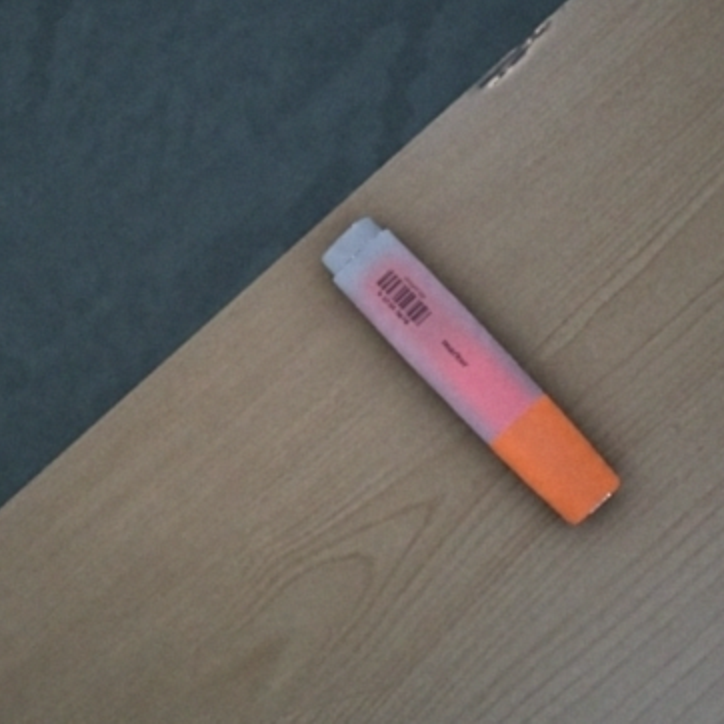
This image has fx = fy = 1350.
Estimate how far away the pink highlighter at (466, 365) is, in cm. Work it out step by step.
Real size ≈ 12.1 cm
Opposite edges: (340, 236), (600, 503)
Size in the image = √((600 − 340)² + (503 − 236)²) = 373 px
Distance = focal length × real size ÷ size in the image = 1350 × 12.1 ÷ 373 = 43.8 cm
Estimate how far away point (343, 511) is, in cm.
45.5
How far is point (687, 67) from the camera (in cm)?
46.1
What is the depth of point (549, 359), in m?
0.453
